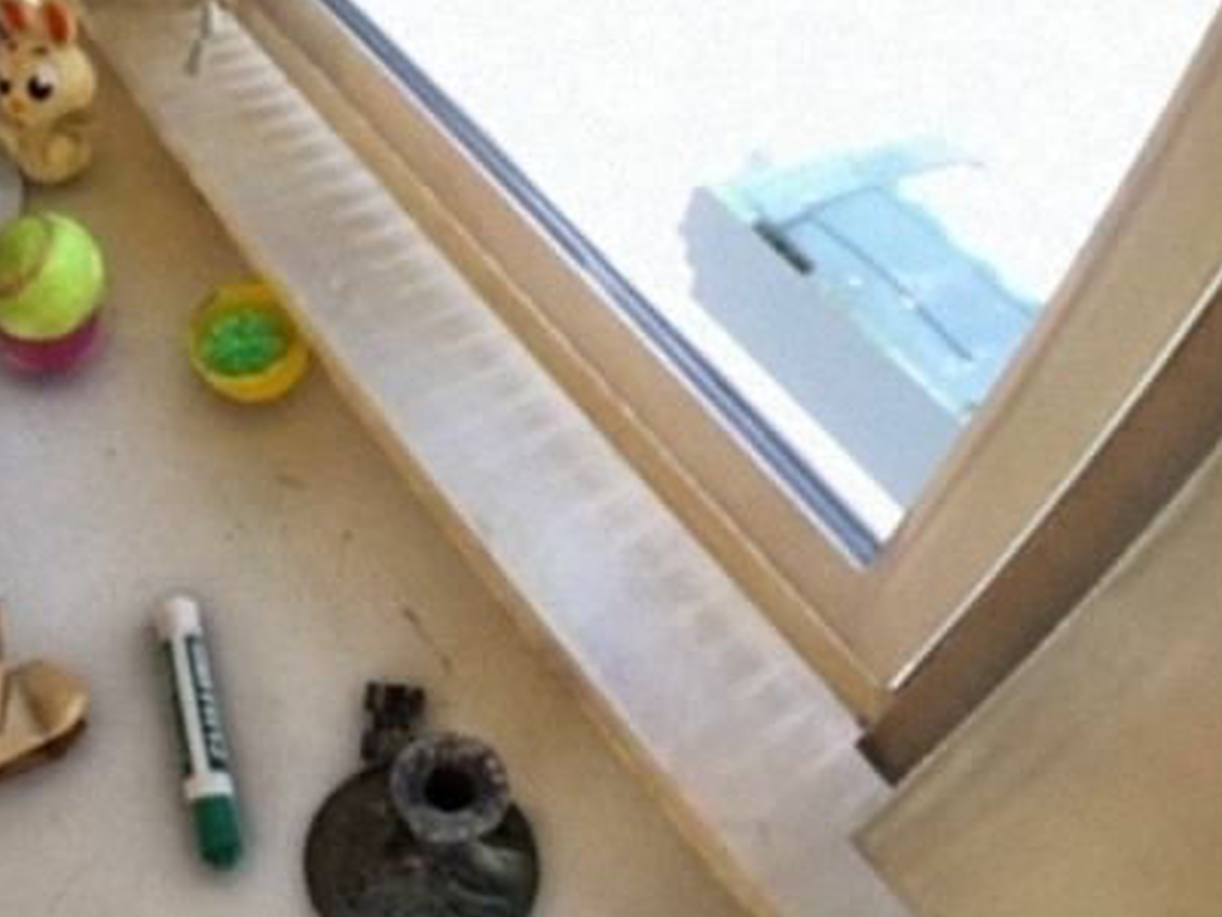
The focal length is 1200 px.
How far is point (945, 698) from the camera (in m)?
0.376
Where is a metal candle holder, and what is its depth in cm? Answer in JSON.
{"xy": [444, 832], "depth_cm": 36.1}
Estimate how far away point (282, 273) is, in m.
0.560
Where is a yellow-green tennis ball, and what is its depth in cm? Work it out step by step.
Location: (44, 285)
Edges: (39, 214), (39, 338)
Size in pixels = 338 − 214 = 124 px
Actual size ≈ 5.9 cm
Distance = focal length × actual size ÷ size in pixels = 1200 × 5.9 ÷ 124 = 57.1 cm
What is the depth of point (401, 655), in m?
0.504
